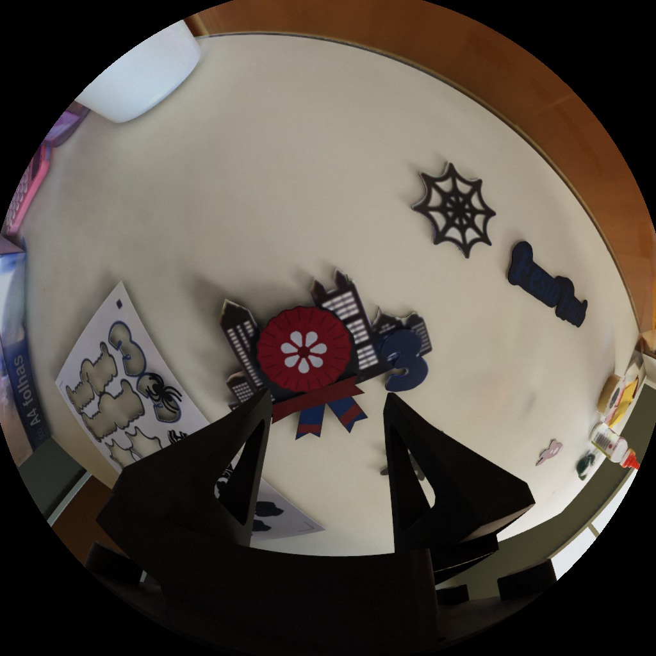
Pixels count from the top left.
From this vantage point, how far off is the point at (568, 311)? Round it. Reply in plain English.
Approximately 14 cm.
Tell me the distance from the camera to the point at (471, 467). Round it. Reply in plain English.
Approximately 5 cm.
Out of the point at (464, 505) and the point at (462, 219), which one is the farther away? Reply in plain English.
It's the point at (462, 219).
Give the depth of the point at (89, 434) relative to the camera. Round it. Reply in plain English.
15 cm.
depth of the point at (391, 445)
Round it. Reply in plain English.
The camera is 9 cm from the point at (391, 445).
